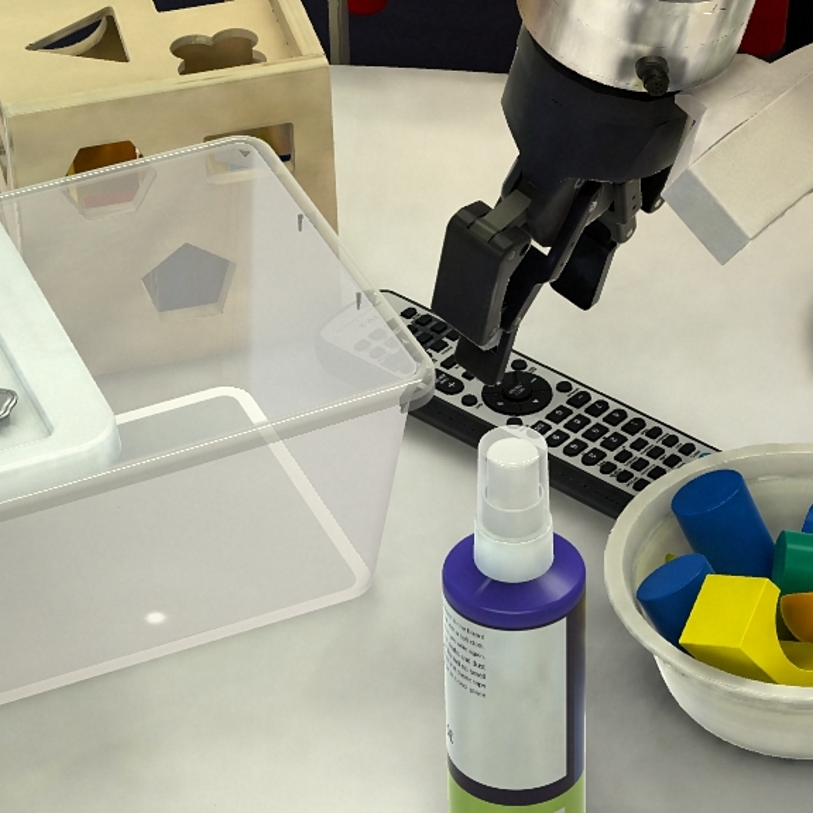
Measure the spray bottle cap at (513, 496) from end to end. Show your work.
True size ≈ 4.0 cm
Edge pixels: (513, 425), (513, 540)
Apparent size = 540 − 425 = 115 px
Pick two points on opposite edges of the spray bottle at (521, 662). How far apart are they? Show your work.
True size ≈ 5.0 cm
Edge pixels: (444, 662), (585, 662)
Apparent size = 585 − 444 = 141 px
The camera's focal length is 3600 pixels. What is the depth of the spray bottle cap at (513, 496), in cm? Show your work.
Distance from the camera = focal length × true size ÷ apparent size = 3600 × 4.0 ÷ 115 = 125.2 cm
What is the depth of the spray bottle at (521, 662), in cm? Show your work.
Distance from the camera = focal length × true size ÷ apparent size = 3600 × 5.0 ÷ 141 = 127.7 cm
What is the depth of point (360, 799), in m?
1.374
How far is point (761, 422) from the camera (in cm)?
155.1
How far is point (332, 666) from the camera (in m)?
1.435
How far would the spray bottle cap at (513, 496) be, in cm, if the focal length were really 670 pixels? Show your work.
Distance from the camera = focal length × true size ÷ apparent size = 670 × 4.0 ÷ 115 = 23.3 cm
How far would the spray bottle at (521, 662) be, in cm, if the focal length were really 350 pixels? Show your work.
Distance from the camera = focal length × true size ÷ apparent size = 350 × 5.0 ÷ 141 = 12.4 cm
